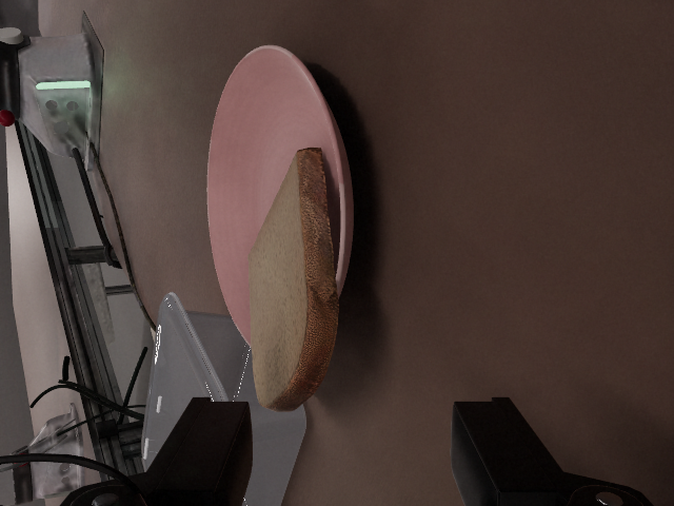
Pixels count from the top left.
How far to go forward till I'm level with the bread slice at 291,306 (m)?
0.167 m
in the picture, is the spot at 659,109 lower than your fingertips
no
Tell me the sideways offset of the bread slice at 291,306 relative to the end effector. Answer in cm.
left 2.9 cm
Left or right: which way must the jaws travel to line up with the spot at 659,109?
right
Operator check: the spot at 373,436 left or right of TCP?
right
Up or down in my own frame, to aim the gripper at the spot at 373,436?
down
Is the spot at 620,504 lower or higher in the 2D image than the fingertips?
lower
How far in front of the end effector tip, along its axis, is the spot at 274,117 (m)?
0.269 m
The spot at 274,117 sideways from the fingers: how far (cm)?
left 4.7 cm
